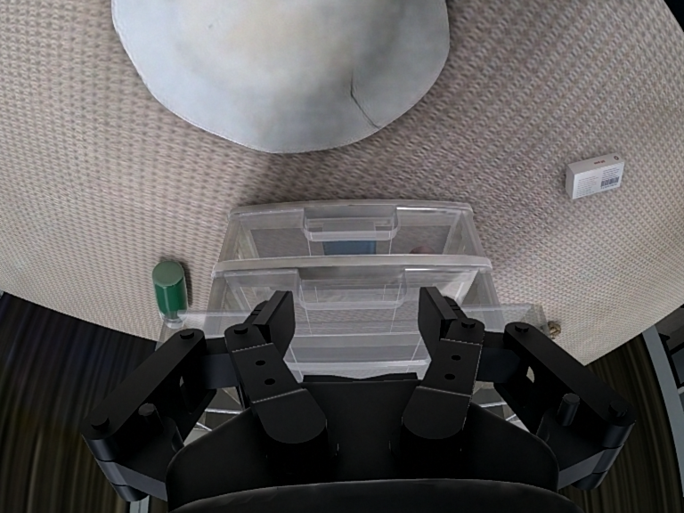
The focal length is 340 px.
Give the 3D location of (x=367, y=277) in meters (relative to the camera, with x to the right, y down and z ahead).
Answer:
(0.018, 0.015, 0.248)

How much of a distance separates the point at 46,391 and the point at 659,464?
1797mm

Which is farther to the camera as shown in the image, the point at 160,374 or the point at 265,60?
the point at 265,60

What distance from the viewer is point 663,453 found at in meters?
0.67

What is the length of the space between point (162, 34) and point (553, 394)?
25.7 cm

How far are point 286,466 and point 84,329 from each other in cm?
84.9

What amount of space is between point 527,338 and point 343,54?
0.18 m

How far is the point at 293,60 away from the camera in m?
0.19

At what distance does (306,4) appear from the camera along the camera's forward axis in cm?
15.8

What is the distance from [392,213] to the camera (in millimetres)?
282

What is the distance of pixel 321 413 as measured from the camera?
6.2cm

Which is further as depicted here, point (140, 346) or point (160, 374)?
point (140, 346)

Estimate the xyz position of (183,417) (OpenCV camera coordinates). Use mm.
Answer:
(-48, 49, 89)

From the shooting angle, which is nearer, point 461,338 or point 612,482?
point 461,338

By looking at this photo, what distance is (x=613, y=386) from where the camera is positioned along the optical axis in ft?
2.91

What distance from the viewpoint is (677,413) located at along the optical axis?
70.8 centimetres

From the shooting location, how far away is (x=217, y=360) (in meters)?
0.10
